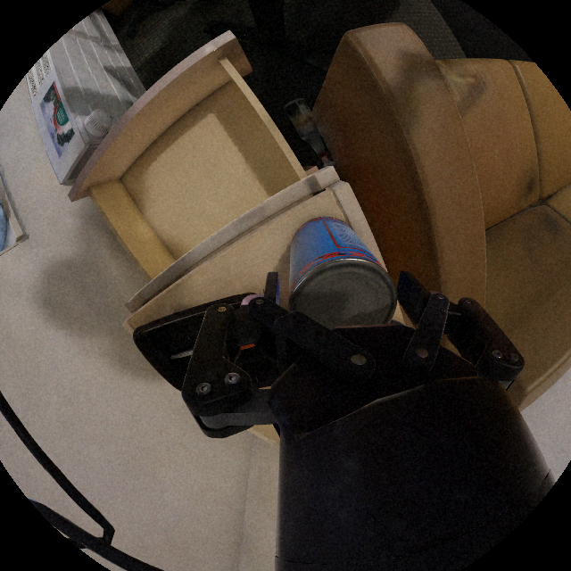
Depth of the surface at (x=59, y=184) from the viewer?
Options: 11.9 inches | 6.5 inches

11.9 inches

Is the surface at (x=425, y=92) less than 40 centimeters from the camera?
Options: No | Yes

Yes

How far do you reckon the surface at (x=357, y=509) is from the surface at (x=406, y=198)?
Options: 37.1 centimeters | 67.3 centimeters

37.1 centimeters

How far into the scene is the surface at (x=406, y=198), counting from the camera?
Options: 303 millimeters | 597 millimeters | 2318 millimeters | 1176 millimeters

303 millimeters

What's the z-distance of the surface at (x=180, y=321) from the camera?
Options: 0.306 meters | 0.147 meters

0.306 meters

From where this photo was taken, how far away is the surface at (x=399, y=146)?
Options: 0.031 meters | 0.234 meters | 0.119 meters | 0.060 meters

0.234 meters

